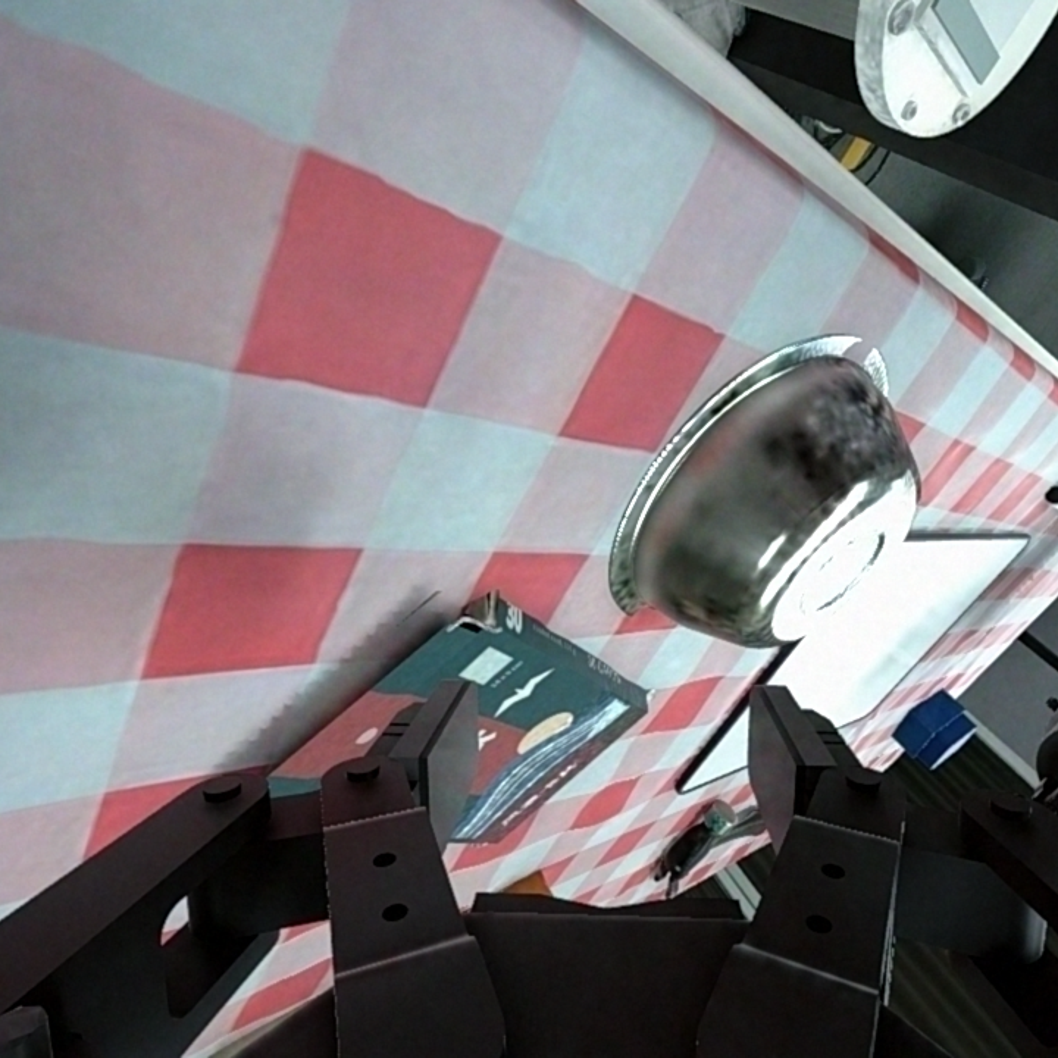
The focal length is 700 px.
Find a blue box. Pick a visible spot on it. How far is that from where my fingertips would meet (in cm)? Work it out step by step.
Where the fingertips would meet: pixel (612, 730), depth ≈ 14.8 cm
Blue box: pixel (922, 733), depth ≈ 83.7 cm
Forward = object depth - fingertip depth = 83.7 - 14.8 = 68.9 cm
Right of the fingertips ≈ 38.5 cm
Down from the fingertips ≈ 20.2 cm
Distance = √(forward² + right² + down²) = √(68.9² + 38.5² + 20.2²) = 81.5 cm
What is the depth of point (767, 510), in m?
0.21
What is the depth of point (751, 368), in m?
0.21
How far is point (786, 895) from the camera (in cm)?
7.2
